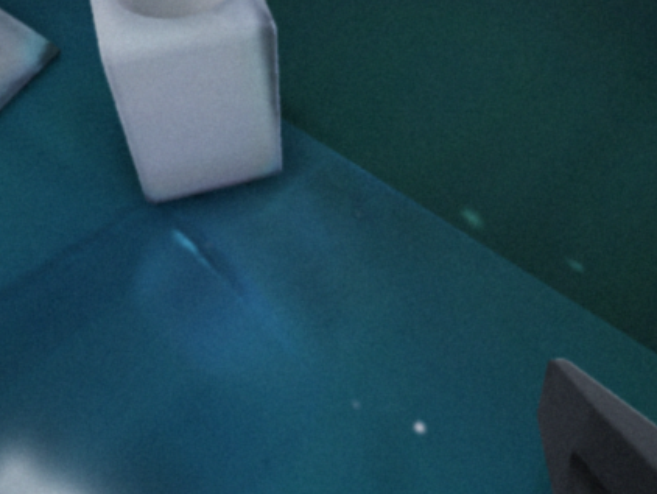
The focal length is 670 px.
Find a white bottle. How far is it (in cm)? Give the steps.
Position in the image: (161, 88)
Endpoints: (107, 80), (276, 46)
Size in pixels = √((276 − 107)² + (80 − 46)²) = 172 px
Physical size ≈ 5.4 cm
Distance from the camera = focal length × physical size / size in pixels = 670 × 5.4 / 172 = 21.0 cm
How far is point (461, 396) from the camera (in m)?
0.218
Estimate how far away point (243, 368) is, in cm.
22.2
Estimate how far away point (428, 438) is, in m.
0.210
